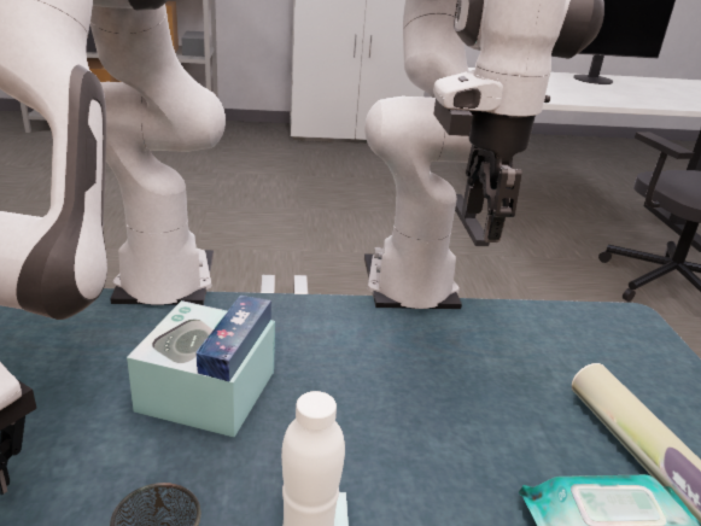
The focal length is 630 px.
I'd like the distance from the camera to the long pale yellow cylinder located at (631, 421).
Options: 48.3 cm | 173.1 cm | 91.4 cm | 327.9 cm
91.4 cm
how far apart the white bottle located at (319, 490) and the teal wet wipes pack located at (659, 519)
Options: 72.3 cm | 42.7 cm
42.7 cm
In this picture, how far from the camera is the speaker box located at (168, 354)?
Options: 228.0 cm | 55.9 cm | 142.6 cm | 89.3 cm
89.3 cm
